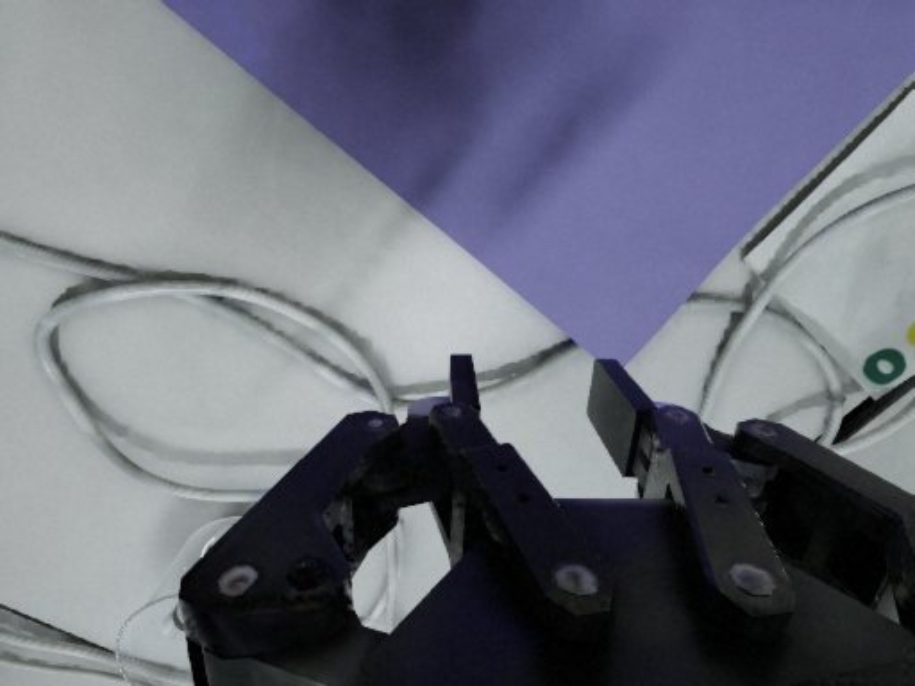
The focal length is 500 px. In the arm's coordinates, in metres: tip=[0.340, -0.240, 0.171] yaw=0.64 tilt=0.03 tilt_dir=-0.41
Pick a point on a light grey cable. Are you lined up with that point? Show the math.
Light grey cable: at (47, 359)
Spot straight below the gripper: (484, 270)
Gap right in the image ≈ -0.257 m
Gap up in the image ≈ -0.061 m
Image right, in the arm's axes = (cos(yaw), sin(yaw)) = (cos(0.64), sin(0.64)) = (0.802, 0.597)
Image up, in the arm's axes = (-sin(yaw), cos(yaw)) = (-0.597, 0.802)
Move = gap right · image right + gap up · image up = -0.257 · (0.802, 0.597) + (-0.061) · (-0.597, 0.802) = (-0.170, -0.202) m
New position = tip + move = (0.340, -0.240) + (-0.170, -0.202) = (0.170, -0.442) m
Distance to move = √((-0.170)² + (-0.202)²) = 0.264 m
Lined up (within 0.02 m)? 0.264 ≥ 0.02, so no
